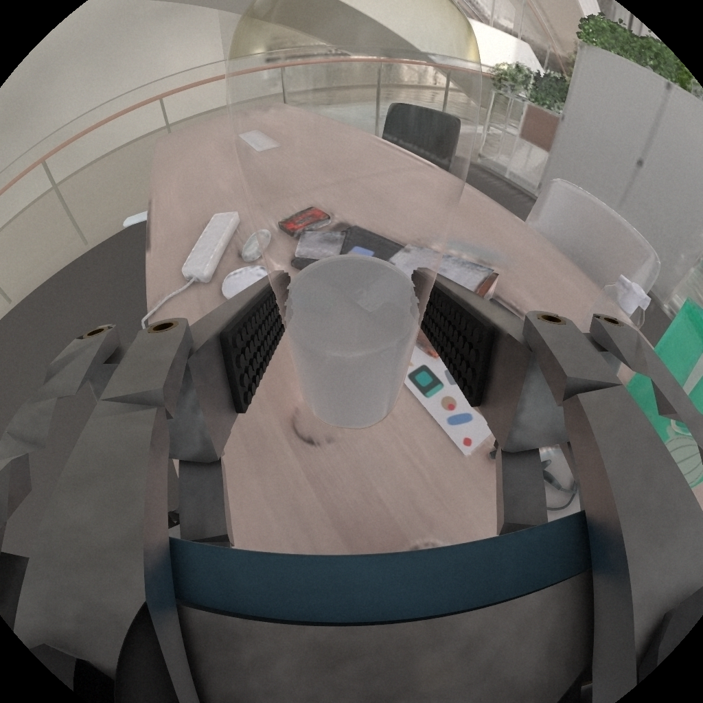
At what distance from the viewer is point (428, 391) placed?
0.435m

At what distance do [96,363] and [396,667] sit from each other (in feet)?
0.182

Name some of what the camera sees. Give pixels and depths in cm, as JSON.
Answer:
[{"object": "clear bottle", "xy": [354, 193], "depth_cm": 5.1}, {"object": "white power adapter", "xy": [208, 246], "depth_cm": 59.4}]

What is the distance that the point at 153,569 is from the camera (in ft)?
0.037

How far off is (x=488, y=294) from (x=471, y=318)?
49.9 centimetres

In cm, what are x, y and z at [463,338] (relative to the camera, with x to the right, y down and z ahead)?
(2.7, -0.3, 7.0)

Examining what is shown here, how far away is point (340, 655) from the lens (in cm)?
1.0

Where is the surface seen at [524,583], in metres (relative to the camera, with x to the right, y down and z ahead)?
(0.011, 0.015, 0.013)

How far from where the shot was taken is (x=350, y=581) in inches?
0.60

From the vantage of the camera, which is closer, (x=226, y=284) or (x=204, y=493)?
(x=204, y=493)

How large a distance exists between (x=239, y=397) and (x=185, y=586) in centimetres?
5.2

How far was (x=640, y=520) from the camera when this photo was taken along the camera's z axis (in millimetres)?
11

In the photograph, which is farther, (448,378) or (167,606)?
(448,378)

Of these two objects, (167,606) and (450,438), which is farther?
(450,438)

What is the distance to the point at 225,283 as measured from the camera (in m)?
0.529

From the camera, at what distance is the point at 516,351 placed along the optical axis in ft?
0.163

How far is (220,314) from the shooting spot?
66 millimetres

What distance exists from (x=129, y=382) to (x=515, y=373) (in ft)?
0.197
